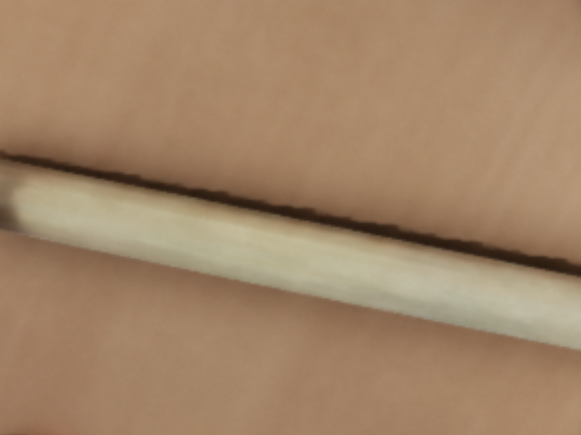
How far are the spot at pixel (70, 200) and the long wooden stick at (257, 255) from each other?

Roughly 3.2 cm.

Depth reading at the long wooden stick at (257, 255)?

Depth: 15.3 cm.

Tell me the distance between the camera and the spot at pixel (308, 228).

Roughly 15.5 cm from the viewpoint.

